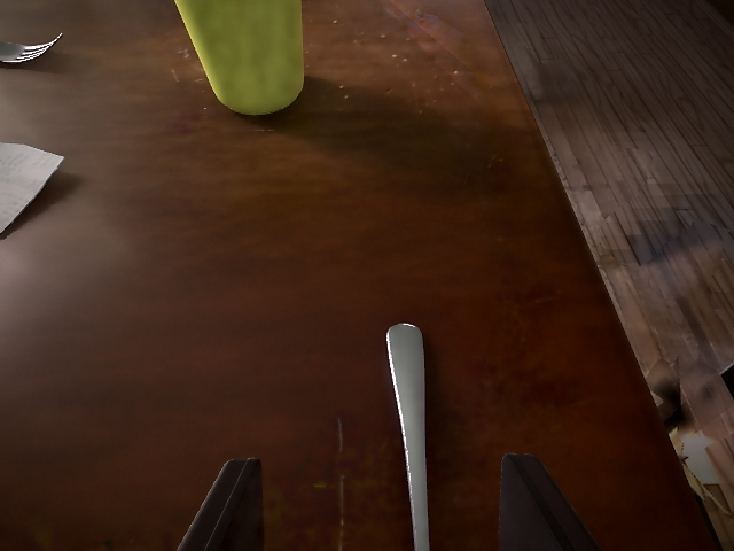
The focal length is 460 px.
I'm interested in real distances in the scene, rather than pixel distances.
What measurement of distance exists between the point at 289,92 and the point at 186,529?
0.247 m

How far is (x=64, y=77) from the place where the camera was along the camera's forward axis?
1.074 ft

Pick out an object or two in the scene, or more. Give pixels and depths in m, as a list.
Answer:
- silver spoon (411, 375): 0.190 m
- silver fork (13, 51): 0.342 m

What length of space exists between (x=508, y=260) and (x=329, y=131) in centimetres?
14.1

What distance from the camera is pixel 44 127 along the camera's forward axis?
294 millimetres

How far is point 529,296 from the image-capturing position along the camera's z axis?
0.221 m

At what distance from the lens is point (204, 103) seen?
1.016ft

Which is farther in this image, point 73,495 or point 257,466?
point 73,495

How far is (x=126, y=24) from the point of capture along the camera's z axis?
14.60 inches

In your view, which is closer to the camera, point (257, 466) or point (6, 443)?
point (257, 466)

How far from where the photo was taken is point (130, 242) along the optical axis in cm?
24.0

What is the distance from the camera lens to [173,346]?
0.206 metres

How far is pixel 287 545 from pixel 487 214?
0.602ft

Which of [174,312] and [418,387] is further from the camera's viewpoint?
[174,312]

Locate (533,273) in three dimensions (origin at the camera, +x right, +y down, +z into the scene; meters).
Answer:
(0.083, -0.001, 0.229)

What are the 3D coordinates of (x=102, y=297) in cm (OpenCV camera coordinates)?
(-12.7, 1.1, 22.0)

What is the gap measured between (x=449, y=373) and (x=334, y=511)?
0.071m

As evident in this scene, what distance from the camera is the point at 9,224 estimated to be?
244 mm
